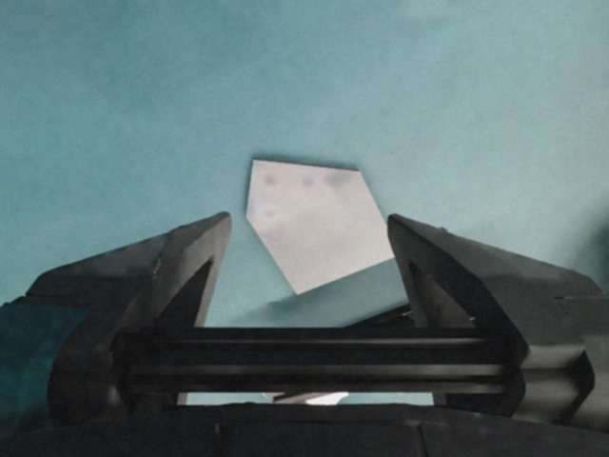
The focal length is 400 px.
distance camera the surface at (189,410)
I need it in cm. Roughly is fine.
Answer: 6cm
Range to the plate at (303,236) in cm? Roughly is fine.
Answer: 23cm
what depth is the surface at (325,408) at
I need it in cm. Roughly is fine.
Answer: 6cm
How far are the surface at (507,58) and the plate at (303,236) from each other in cm? Roughly is fine.
Answer: 13cm
Camera distance of the surface at (89,45) in cm? Roughly is fine.
Answer: 18cm
What's the depth to the surface at (262,322) in cm? Roughly is fine.
Answer: 28cm
How far into the scene is the surface at (507,58), counting from the camera in cm? Roughly is fine.
Answer: 18cm
